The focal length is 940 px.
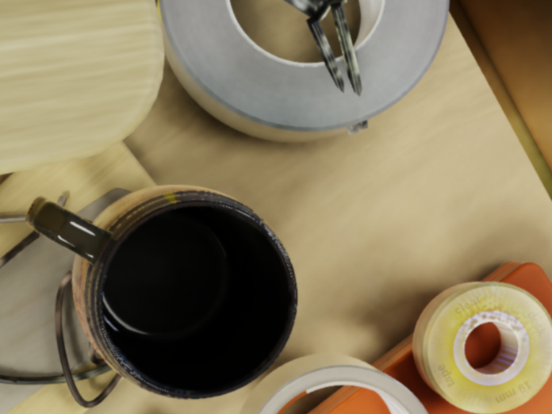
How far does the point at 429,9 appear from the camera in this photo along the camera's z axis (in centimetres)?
48.0

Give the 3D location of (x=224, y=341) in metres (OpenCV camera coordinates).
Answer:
(-0.026, 0.067, 0.472)

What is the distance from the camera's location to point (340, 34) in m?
0.465

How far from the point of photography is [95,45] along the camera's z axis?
219 mm

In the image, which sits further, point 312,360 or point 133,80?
point 312,360

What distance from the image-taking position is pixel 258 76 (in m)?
0.467

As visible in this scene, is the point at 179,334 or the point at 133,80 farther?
the point at 179,334

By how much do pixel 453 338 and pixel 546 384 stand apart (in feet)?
0.224

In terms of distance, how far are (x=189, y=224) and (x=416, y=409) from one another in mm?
145

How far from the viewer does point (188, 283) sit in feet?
1.588

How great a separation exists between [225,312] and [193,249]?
0.120 feet

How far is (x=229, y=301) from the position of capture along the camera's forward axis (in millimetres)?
487

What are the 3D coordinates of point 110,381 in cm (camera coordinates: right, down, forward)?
(-8.6, 9.1, 48.6)

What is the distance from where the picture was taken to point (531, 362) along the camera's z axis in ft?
1.550

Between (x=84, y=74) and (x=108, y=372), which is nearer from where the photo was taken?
(x=84, y=74)

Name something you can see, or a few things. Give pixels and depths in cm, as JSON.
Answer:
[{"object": "mug", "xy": [172, 276], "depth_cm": 48.1}, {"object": "small yellow tape roll", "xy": [499, 389], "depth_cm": 47.0}]

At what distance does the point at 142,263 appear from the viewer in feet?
1.565
